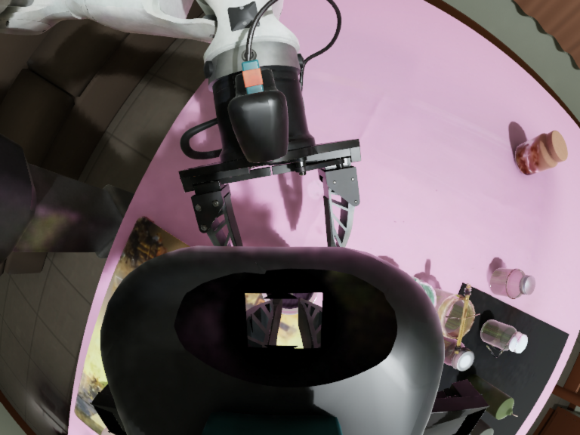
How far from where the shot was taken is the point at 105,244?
444 mm

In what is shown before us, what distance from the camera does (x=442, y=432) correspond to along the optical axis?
65 millimetres

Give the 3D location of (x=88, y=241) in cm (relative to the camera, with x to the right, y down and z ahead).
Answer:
(-36.5, 4.3, 38.6)

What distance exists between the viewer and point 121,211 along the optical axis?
0.459m

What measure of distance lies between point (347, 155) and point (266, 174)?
0.068 m

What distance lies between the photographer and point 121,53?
0.922 m

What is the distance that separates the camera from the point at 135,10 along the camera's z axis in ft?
0.482

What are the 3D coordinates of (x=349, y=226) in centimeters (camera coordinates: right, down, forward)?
(5.0, 0.8, 21.9)

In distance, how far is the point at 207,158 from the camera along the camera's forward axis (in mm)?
236

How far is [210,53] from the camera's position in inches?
6.41

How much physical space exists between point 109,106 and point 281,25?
4.428 feet

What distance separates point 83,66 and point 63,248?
0.950 meters

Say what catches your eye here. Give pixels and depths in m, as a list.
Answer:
- clear jar (503, 285): 0.297 m
- brown jar (529, 153): 0.312 m
- small bottle (496, 331): 0.286 m
- long thin yellow stick (469, 290): 0.254 m

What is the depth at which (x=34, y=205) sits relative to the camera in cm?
22.1

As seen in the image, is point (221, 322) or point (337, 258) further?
point (221, 322)

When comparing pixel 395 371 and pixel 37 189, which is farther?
pixel 37 189

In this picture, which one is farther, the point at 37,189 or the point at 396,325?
the point at 37,189

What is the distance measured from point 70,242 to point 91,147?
3.534 ft
